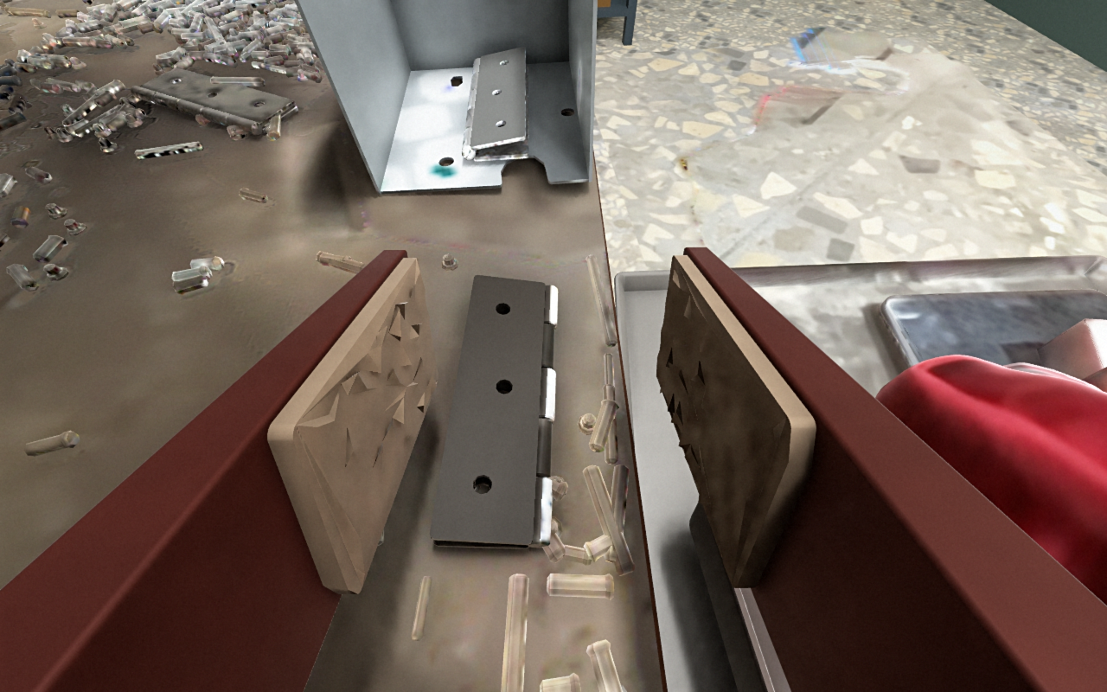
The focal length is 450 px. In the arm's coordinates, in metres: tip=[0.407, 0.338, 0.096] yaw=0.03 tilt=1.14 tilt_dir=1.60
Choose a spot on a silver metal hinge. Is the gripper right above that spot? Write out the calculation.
Silver metal hinge: at (491, 80)
Where the gripper would land: (547, 385)
Error right in the picture ≈ -0.019 m
Error up in the picture ≈ 0.116 m
Picture right, in the arm's axes = (cos(yaw), sin(yaw)) = (cos(0.03), sin(0.03)) = (1.000, 0.030)
Picture up, in the arm's axes = (-sin(yaw), cos(yaw)) = (-0.030, 1.000)
Move = error right * picture right + error up * picture up = -0.019 * (1.000, 0.030) + 0.116 * (-0.030, 1.000) = (-0.022, 0.115) m
Goal = tip + move = (0.407, 0.338) + (-0.022, 0.115) = (0.385, 0.453) m
Length of the move = sqrt((-0.022)^2 + 0.115^2) = 0.117 m
Lined up (within 0.02 m)? 0.117 >= 0.02, so no
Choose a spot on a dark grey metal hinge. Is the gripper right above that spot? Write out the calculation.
Dark grey metal hinge: at (509, 336)
Where the gripper would land: (547, 385)
Error right in the picture ≈ -0.008 m
Error up in the picture ≈ 0.011 m
Picture right, in the arm's axes = (cos(yaw), sin(yaw)) = (cos(0.03), sin(0.03)) = (1.000, 0.030)
Picture up, in the arm's axes = (-sin(yaw), cos(yaw)) = (-0.030, 1.000)
Move = error right * picture right + error up * picture up = -0.008 * (1.000, 0.030) + 0.011 * (-0.030, 1.000) = (-0.008, 0.011) m
Goal = tip + move = (0.407, 0.338) + (-0.008, 0.011) = (0.399, 0.349) m
Length of the move = sqrt((-0.008)^2 + 0.011^2) = 0.014 m
Lined up (within 0.02 m)? 0.014 < 0.02, so yes
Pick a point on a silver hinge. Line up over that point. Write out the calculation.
Silver hinge: at (220, 104)
Where the gripper would land: (547, 385)
Error right in the picture ≈ -0.113 m
Error up in the picture ≈ 0.112 m
Picture right, in the arm's axes = (cos(yaw), sin(yaw)) = (cos(0.03), sin(0.03)) = (1.000, 0.030)
Picture up, in the arm's axes = (-sin(yaw), cos(yaw)) = (-0.030, 1.000)
Move = error right * picture right + error up * picture up = -0.113 * (1.000, 0.030) + 0.112 * (-0.030, 1.000) = (-0.116, 0.109) m
Goal = tip + move = (0.407, 0.338) + (-0.116, 0.109) = (0.291, 0.447) m
Length of the move = sqrt((-0.116)^2 + 0.109^2) = 0.159 m
Lined up before the move (within 0.02 m)? 0.159 >= 0.02, so no
